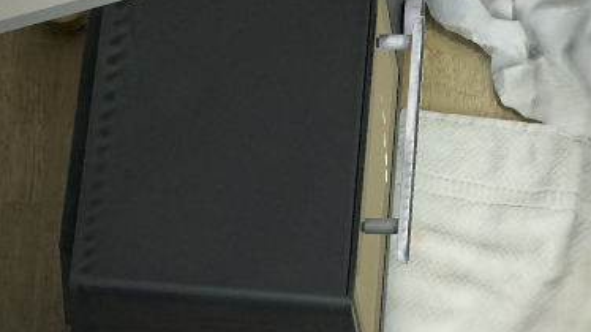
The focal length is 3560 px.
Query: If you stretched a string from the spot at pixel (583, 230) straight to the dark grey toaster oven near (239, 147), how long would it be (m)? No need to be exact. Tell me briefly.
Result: Roughly 0.3 meters.
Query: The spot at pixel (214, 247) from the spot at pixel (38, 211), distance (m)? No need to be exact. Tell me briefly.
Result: Estimated: 0.3 meters.
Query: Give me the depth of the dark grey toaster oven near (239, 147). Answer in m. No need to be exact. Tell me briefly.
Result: 2.6 meters.
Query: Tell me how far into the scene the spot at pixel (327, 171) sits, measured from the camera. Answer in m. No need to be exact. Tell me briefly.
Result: Somewhere near 2.6 meters.
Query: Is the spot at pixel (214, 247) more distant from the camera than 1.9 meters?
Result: yes
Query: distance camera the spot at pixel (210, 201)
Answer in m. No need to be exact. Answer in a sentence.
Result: The depth is 2.6 meters.
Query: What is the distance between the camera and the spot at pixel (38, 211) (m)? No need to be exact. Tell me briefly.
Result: 2.8 meters or so.
